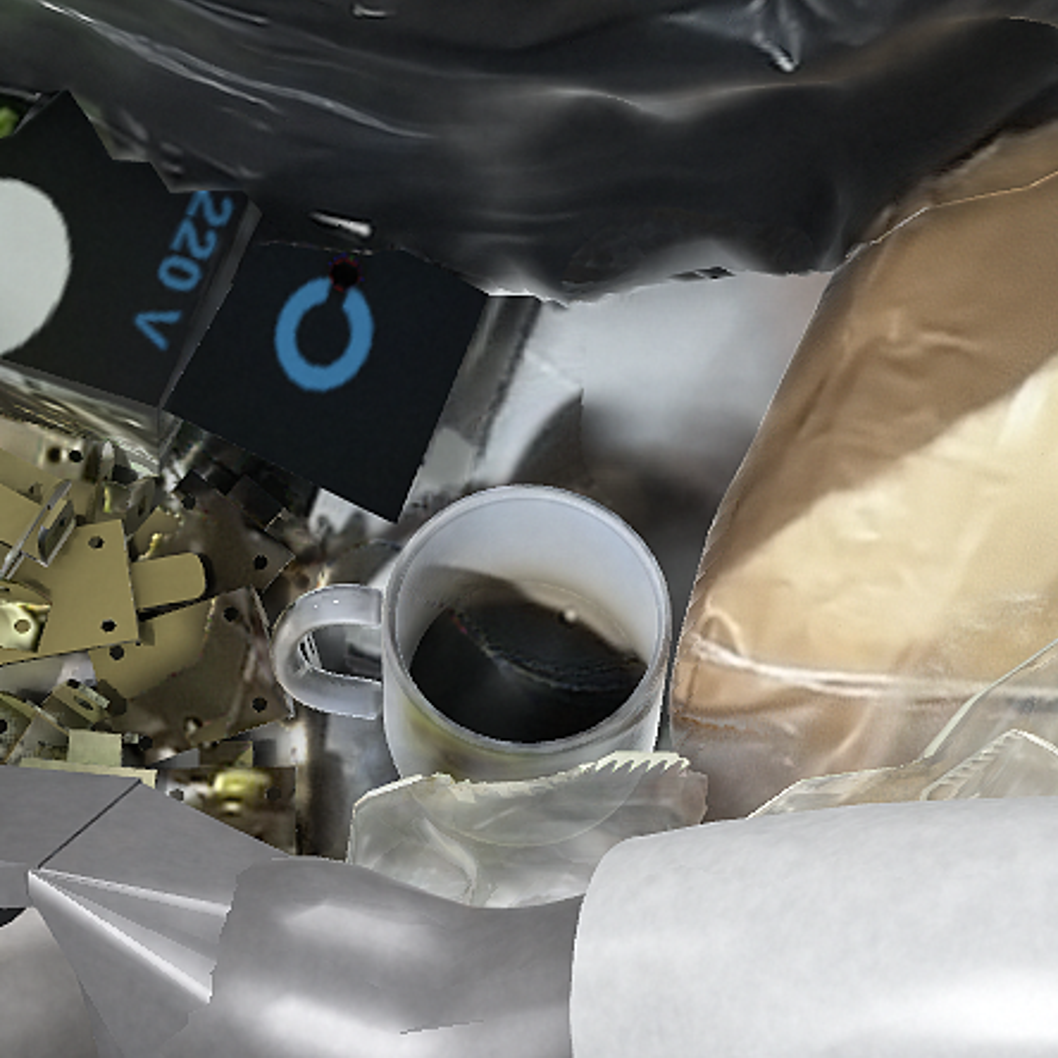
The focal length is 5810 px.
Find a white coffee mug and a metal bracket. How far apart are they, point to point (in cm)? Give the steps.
White coffee mug: at (506, 613), depth ≈ 169.0 cm
Metal bracket: at (32, 604), depth ≈ 167.2 cm
Gap in the image plane ≈ 13.6 cm
Depth gap = 169.0 − 167.2 = 1.8 cm
Straight-line distance = √(gap in the image plane² + depth gap²) = √(13.6² + 1.8²) = 13.7 cm
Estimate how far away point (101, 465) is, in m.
1.69
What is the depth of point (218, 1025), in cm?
124.2
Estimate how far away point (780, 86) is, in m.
1.64
